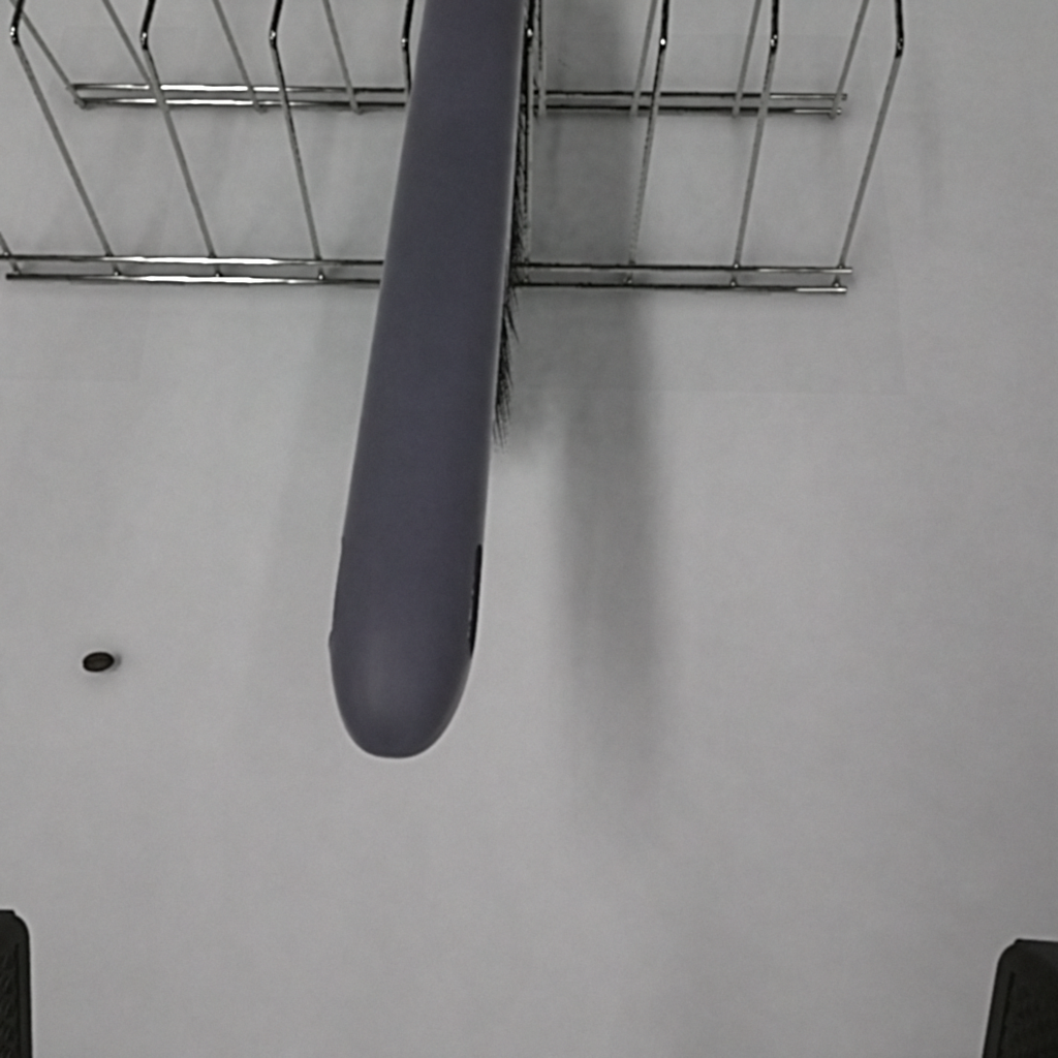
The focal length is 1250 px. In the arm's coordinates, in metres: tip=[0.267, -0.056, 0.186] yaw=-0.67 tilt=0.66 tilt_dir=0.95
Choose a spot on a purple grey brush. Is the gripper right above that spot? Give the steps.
Purple grey brush: at (419, 687)
Where the gripper would land: (527, 1057)
Gap right in the image ~ -0.022 m
Gap up in the image ~ 0.059 m
Image right, in the arm's axes = (cos(yaw), sin(yaw)) = (cos(-0.67), sin(-0.67)) = (0.784, -0.621)
Image up, in the arm's axes = (-sin(yaw), cos(yaw)) = (0.621, 0.784)
Move = gap right * image right + gap up * image up = -0.022 * (0.784, -0.621) + 0.059 * (0.621, 0.784) = (0.019, 0.060) m
Goal = tip + move = (0.267, -0.056) + (0.019, 0.060) = (0.286, 0.004) m
Length of the move = sqrt(0.019**2 + 0.060**2) = 0.063 m
Lined up (within 0.02 m)? 0.063 >= 0.02, so no
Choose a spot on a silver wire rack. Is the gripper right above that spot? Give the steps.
Silver wire rack: at (110, 257)
Where the gripper would land: (527, 1057)
Gap right in the image ~ -0.163 m
Gap up in the image ~ 0.252 m
Image right, in the arm's axes = (cos(yaw), sin(yaw)) = (cos(-0.67), sin(-0.67)) = (0.784, -0.621)
Image up, in the arm's axes = (-sin(yaw), cos(yaw)) = (0.621, 0.784)
Move = gap right * image right + gap up * image up = -0.163 * (0.784, -0.621) + 0.252 * (0.621, 0.784) = (0.029, 0.299) m
Goal = tip + move = (0.267, -0.056) + (0.029, 0.299) = (0.296, 0.243) m
Length of the move = sqrt(0.029**2 + 0.299**2) = 0.300 m
Lined up (within 0.02 m)? 0.300 >= 0.02, so no
